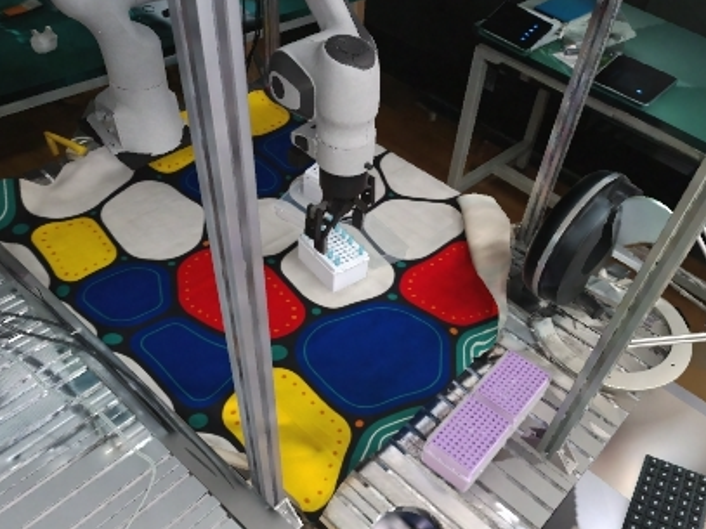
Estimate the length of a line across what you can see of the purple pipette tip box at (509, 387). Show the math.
Real span ≈ 8.8 cm
Opposite edges: (489, 370), (533, 407)
Apparent span = sqrt((533 - 489)^2 + (407 - 370)^2) = 57 px
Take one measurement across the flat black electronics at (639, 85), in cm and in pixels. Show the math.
Real span ≈ 18.7 cm
Opposite edges: (601, 68), (662, 95)
Apparent span = sqrt((662 - 601)^2 + (95 - 68)^2) = 67 px
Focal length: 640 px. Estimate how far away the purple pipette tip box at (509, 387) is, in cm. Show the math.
Depth = focal length * real span / apparent span = 640 * 8.8 / 57 = 98.8 cm
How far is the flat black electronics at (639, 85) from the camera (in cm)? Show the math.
Depth = focal length * real span / apparent span = 640 * 18.7 / 67 = 178.6 cm
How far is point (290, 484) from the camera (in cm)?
90.8
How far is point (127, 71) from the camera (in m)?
1.218
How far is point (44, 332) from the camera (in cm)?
96.1
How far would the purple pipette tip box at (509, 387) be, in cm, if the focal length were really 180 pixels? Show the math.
Depth = focal length * real span / apparent span = 180 * 8.8 / 57 = 27.8 cm
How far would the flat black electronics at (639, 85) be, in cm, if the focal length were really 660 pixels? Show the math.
Depth = focal length * real span / apparent span = 660 * 18.7 / 67 = 184.2 cm
